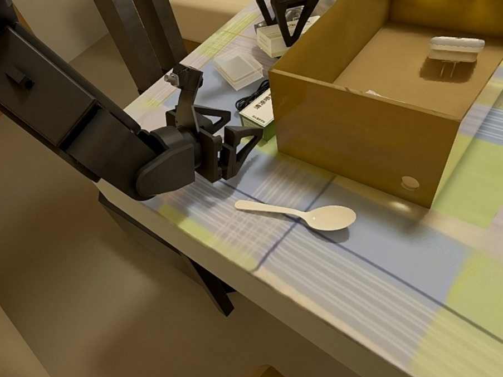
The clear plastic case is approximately 0.063 m in width.
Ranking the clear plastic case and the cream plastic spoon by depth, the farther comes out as the clear plastic case.
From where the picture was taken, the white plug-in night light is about 0.501 m away.
